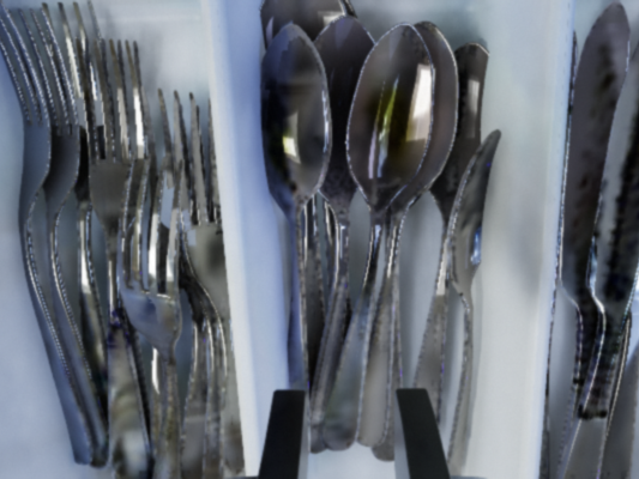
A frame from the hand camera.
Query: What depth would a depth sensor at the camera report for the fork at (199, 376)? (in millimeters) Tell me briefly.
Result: About 218 mm.
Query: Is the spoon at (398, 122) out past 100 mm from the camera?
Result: yes
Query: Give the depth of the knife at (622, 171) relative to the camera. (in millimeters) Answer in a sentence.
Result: It's roughly 197 mm from the lens.
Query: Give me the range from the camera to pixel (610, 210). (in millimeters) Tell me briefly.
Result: 201 mm, roughly.
